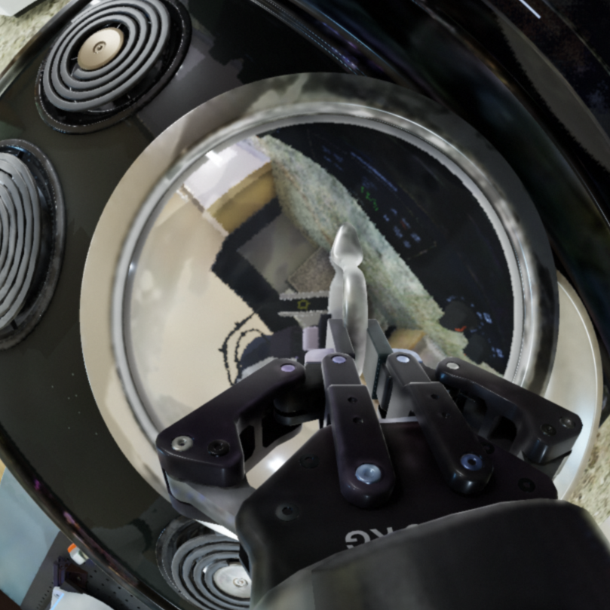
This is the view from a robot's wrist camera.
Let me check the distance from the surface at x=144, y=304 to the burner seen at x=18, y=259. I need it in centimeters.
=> 18.6 cm.
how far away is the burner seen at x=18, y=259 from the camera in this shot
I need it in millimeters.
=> 257 mm.
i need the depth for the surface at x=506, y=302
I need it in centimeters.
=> 20.9 cm.
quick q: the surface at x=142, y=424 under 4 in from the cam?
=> No.
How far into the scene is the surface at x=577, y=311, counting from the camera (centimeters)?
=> 21.9 cm.
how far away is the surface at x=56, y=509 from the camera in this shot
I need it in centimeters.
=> 28.5 cm.
